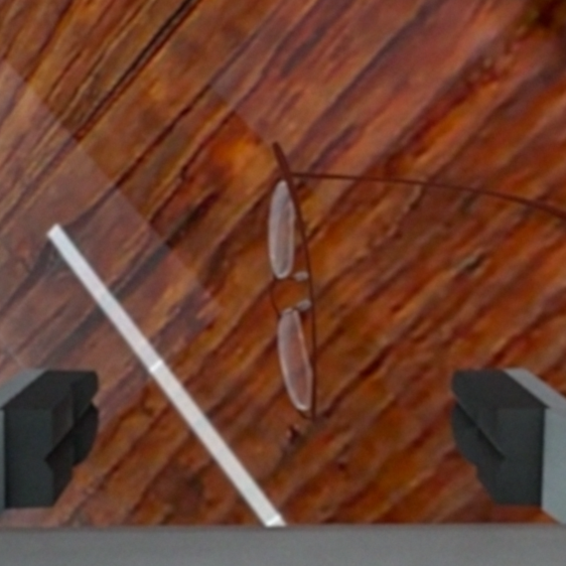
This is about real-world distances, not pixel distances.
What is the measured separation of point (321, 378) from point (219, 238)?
97mm

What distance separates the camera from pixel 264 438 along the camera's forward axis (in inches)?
9.68

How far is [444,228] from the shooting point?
0.187 m

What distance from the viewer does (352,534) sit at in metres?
0.040

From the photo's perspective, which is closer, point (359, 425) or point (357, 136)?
point (357, 136)

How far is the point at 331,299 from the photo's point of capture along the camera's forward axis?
21.2 cm

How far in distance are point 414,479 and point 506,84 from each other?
20.7 cm

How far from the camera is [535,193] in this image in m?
0.172

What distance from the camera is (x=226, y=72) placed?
18.9cm

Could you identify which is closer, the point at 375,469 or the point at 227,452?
the point at 375,469

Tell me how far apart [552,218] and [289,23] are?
16.3 centimetres

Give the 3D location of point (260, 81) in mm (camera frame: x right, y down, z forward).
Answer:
(-12, -114, 186)

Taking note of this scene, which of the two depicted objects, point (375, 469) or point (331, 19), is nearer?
point (331, 19)

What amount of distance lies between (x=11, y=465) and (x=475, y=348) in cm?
19.1

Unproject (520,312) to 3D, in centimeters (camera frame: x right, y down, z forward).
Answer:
(11.5, 1.0, 19.0)

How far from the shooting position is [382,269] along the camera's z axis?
200 millimetres

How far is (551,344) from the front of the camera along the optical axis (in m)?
0.191
